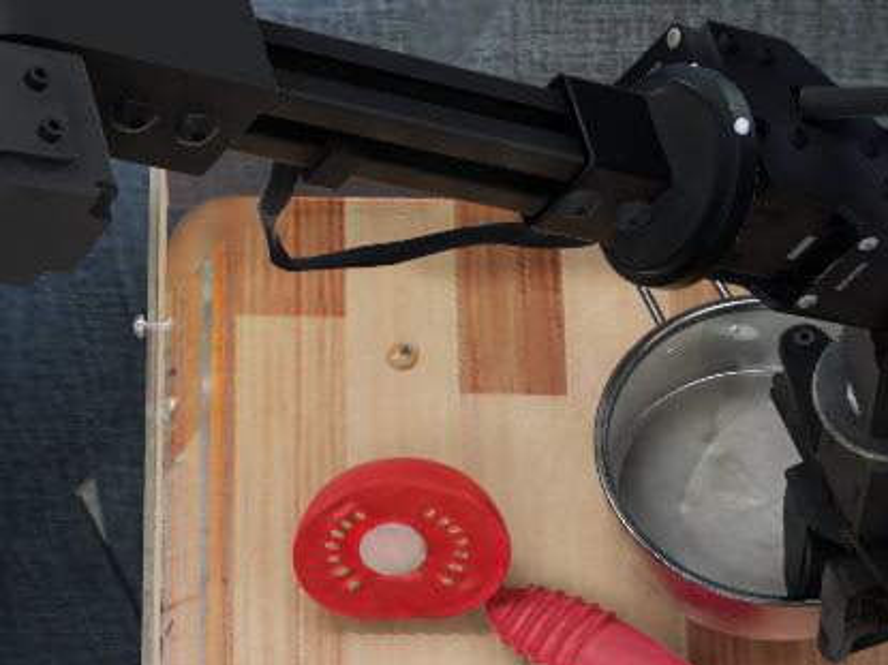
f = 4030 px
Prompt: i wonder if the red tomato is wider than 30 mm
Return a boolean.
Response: true

